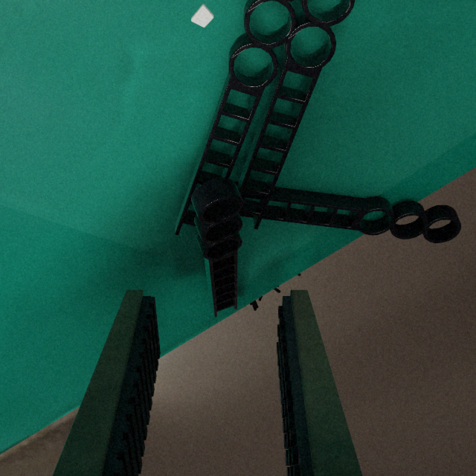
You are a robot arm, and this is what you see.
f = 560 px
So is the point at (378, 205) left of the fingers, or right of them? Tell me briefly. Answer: Right, I think.
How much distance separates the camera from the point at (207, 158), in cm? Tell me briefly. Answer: The camera is 12 centimetres from the point at (207, 158).
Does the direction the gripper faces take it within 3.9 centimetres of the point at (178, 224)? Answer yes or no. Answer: yes
